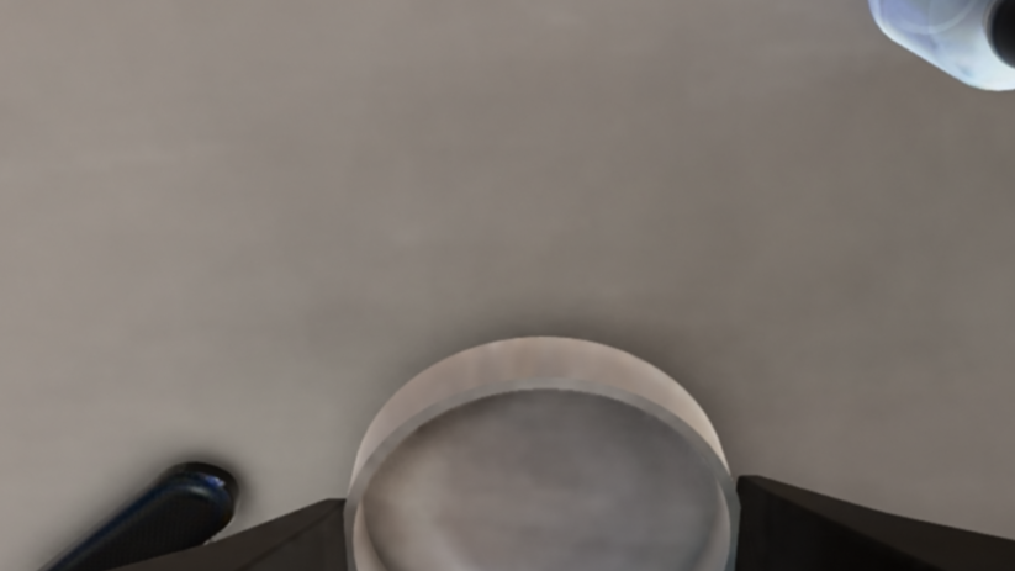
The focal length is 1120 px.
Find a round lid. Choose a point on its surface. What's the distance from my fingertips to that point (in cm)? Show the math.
Where the fingertips would meet: pixel (542, 537), depth ≈ 13.5 cm
Round lid: pixel (619, 475), depth ≈ 13.7 cm
Ahead = object depth - fingertip depth = 13.7 - 13.5 = 0.2 cm
Right of the fingertips ≈ 1.0 cm
Down from the fingertips ≈ -0.7 cm
Straight-line distance = √(ahead² + right² + down²) = √(0.2² + 1.0² + (-0.7)²) = 1.2 cm
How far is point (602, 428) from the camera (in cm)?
13.4
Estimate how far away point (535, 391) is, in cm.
13.2
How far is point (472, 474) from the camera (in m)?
0.136
